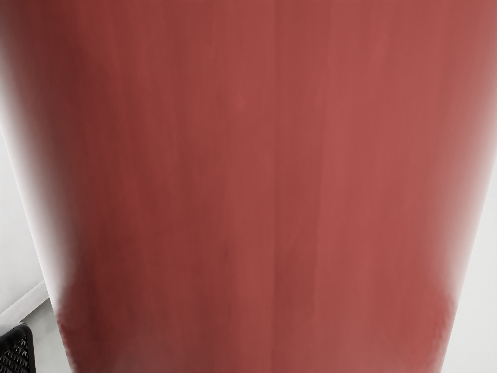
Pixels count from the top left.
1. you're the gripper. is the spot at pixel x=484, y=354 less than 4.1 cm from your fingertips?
no
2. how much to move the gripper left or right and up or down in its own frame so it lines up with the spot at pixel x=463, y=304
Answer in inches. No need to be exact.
The gripper should go 3 in to the right and 1 in down.
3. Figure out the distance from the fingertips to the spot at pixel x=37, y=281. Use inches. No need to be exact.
About 5 in straight-line.
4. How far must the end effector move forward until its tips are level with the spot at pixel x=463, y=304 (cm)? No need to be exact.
8 cm.
